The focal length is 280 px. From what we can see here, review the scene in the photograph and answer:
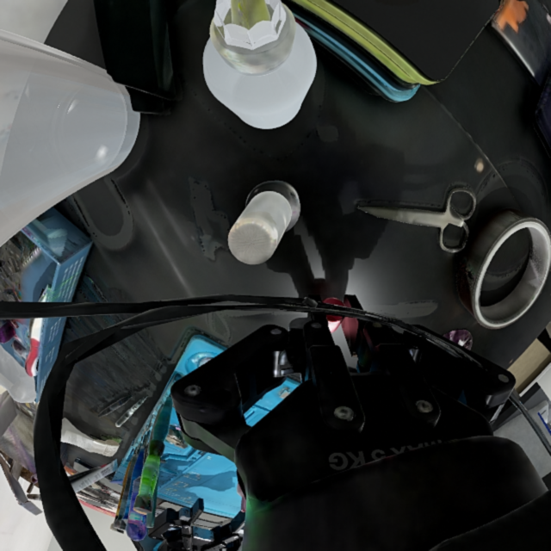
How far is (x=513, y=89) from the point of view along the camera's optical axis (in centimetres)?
10.7

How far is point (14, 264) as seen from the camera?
0.138 metres

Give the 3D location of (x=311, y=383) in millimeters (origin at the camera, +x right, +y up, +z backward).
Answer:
(12, -37, -89)

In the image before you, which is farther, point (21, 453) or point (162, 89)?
point (21, 453)

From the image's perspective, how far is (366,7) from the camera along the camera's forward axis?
6.0 centimetres

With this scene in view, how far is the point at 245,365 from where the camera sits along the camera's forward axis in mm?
97

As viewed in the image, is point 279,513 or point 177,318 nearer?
point 279,513

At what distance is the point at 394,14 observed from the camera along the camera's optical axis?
6.0 cm

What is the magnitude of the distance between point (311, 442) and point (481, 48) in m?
0.226

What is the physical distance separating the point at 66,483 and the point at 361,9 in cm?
14.2

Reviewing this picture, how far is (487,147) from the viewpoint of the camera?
0.128 meters

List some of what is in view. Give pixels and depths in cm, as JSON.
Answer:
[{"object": "steel scissors", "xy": [430, 217], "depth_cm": 14.8}, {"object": "tape roll", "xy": [492, 225], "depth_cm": 14.1}, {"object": "black block", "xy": [145, 30], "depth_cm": 8.2}]

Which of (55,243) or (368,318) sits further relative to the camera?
(55,243)

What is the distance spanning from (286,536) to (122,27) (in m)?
0.184

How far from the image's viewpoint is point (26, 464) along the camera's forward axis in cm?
20.3

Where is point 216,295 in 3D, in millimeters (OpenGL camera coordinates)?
(-17, -6, -81)

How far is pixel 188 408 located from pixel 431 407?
0.073 metres

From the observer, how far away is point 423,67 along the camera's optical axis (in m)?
0.070
